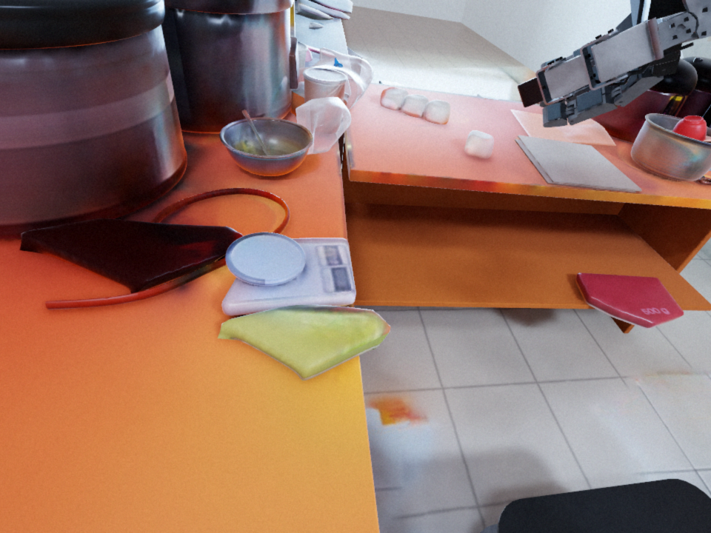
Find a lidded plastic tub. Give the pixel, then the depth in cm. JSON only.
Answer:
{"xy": [323, 92], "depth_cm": 101.1}

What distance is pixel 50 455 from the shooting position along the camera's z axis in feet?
1.377

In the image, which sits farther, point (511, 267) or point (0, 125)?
point (511, 267)

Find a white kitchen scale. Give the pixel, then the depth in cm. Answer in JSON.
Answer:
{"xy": [281, 275], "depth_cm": 59.0}

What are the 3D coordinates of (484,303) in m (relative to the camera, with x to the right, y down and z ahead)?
(0.435, 0.122, 1.278)

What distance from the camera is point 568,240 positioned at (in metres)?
1.622

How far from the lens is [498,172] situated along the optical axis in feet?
3.268

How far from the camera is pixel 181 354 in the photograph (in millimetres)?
521

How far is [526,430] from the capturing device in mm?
1380

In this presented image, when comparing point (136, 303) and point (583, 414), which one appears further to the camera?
point (583, 414)

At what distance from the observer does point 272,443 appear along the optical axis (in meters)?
0.445

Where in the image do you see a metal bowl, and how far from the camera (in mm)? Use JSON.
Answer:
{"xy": [286, 141], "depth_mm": 956}

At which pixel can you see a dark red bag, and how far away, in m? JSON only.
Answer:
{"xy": [121, 257], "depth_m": 0.599}

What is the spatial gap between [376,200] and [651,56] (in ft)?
4.663

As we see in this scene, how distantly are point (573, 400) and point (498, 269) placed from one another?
24.59 inches

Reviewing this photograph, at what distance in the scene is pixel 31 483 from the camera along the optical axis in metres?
0.400

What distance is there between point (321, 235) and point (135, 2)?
43.5cm

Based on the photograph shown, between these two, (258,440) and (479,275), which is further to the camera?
(479,275)

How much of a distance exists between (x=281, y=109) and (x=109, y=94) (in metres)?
0.538

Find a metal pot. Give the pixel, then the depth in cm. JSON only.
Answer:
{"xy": [661, 152], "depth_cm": 106.2}

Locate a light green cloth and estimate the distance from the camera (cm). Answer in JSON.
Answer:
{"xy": [334, 340], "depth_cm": 52.8}

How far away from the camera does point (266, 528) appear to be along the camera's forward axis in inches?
15.11

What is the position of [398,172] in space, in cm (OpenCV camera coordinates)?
(10.5, -22.4, 93.0)
